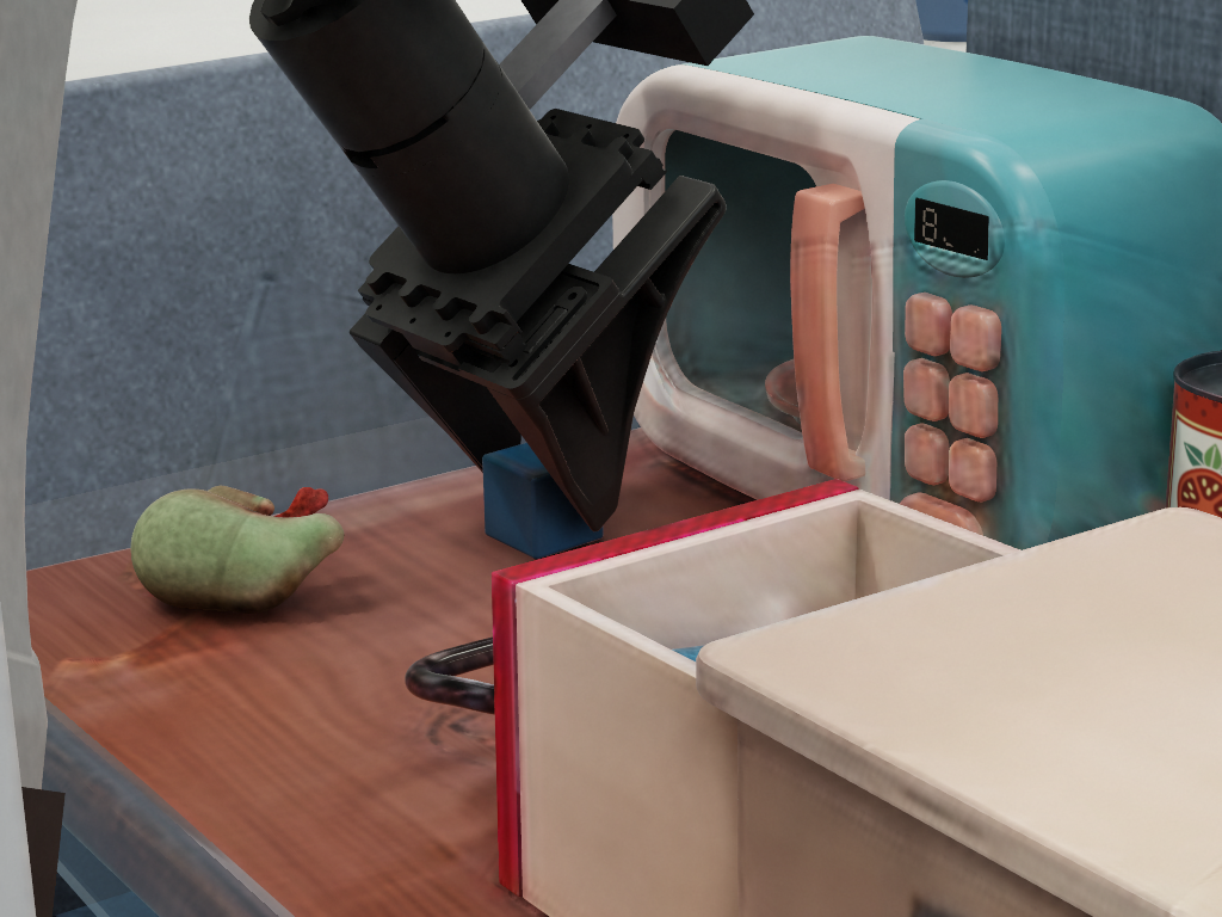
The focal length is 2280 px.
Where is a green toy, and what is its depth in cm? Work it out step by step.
Location: (214, 533)
Opposite edges: (130, 548), (335, 551)
Apparent size = sqrt((335 - 130)^2 + (551 - 548)^2) = 205 px
Physical size ≈ 6.7 cm
Depth = focal length * physical size / apparent size = 2280 * 6.7 / 205 = 74.5 cm
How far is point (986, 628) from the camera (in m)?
0.48
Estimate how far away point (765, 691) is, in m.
0.46
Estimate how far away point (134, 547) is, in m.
0.75
